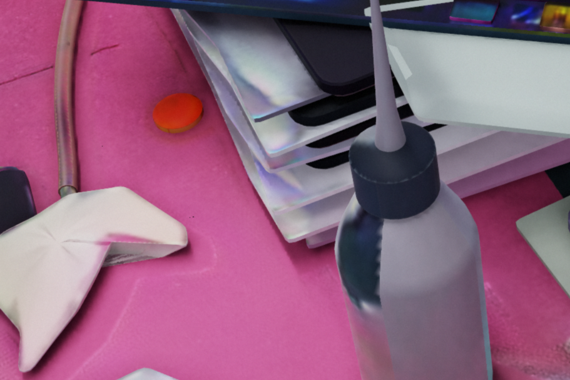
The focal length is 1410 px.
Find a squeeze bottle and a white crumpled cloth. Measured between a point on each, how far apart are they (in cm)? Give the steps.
Squeeze bottle: pixel (403, 267), depth ≈ 46.0 cm
White crumpled cloth: pixel (35, 281), depth ≈ 59.4 cm
Offset in the image plane ≈ 14.8 cm
Depth offset = 59.4 − 46.0 = 13.4 cm
Total distance = √(offset in the image plane² + depth offset²) = √(14.8² + 13.4²) = 20.0 cm
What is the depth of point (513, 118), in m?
0.531
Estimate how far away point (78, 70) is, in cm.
70.3
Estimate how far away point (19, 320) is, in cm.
58.6
